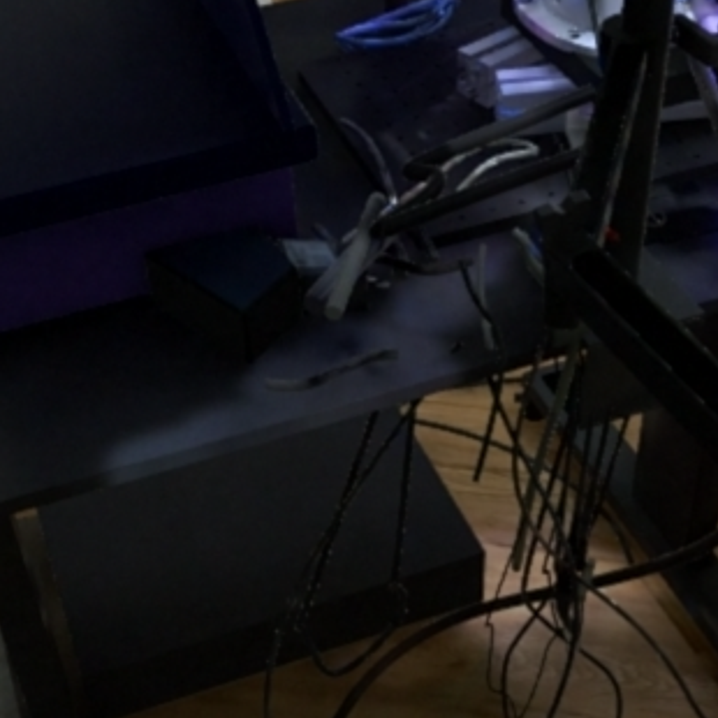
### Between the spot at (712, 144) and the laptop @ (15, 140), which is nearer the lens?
The laptop @ (15, 140)

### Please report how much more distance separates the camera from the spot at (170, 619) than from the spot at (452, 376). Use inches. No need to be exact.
About 22 inches

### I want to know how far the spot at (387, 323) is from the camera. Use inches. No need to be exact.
About 38 inches

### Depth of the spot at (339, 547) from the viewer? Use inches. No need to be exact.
About 61 inches

